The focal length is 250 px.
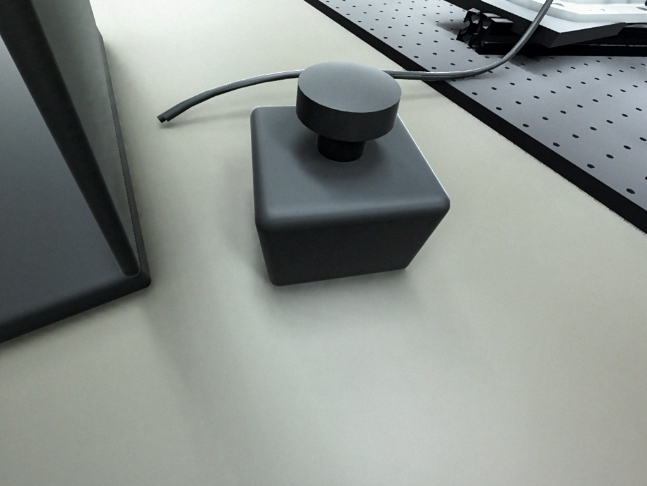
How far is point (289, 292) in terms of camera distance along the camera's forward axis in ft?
0.44

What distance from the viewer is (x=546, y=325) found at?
134 millimetres

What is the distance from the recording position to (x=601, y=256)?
163 mm

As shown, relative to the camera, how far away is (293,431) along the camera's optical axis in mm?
101

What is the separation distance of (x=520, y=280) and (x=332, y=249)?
0.12 metres

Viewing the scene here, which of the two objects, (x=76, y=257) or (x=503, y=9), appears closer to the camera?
(x=76, y=257)

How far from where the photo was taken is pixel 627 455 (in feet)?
0.34

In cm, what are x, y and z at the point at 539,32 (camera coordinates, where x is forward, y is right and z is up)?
(27.2, 23.5, 22.8)

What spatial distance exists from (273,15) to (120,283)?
17.28 inches

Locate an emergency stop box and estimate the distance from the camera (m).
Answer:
(356,160), 0.108 m

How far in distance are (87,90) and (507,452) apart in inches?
8.52

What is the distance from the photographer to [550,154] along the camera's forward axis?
20.8cm

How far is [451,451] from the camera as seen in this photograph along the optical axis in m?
0.10

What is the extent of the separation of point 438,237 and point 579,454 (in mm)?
113

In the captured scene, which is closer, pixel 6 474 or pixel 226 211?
pixel 6 474

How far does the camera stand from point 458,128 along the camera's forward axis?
0.24 m

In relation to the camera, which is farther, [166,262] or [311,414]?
[166,262]

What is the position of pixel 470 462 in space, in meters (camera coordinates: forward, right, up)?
(0.100, 0.059, -0.088)
